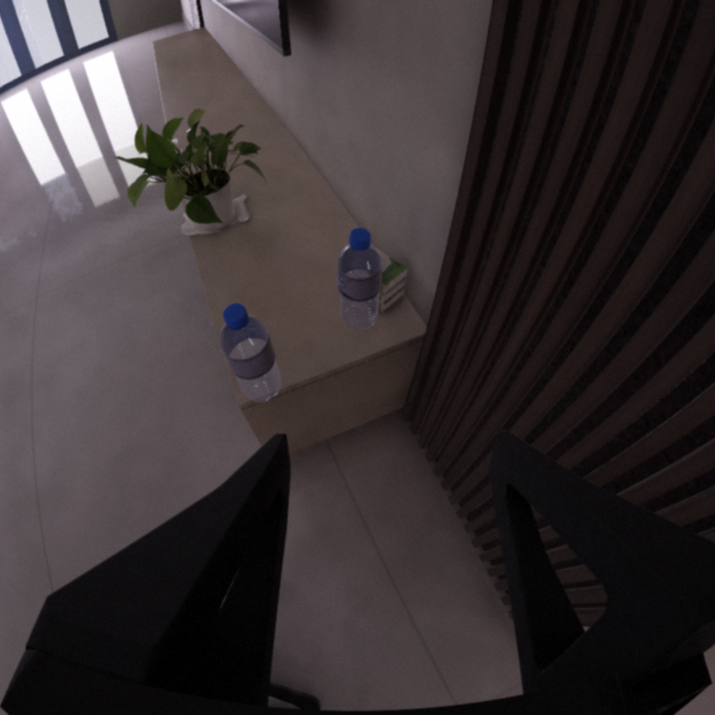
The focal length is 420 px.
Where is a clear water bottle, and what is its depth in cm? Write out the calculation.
Location: (367, 276)
Edges: (337, 286), (380, 286)
Size in the image = 380 - 337 = 43 px
Physical size ≈ 6.4 cm
Depth = focal length * physical size / size in the image = 420 * 6.4 / 43 = 62.5 cm
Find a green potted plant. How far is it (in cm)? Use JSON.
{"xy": [210, 189], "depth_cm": 81.9}
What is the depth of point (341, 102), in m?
0.685
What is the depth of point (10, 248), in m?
1.301
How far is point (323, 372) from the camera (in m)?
0.674
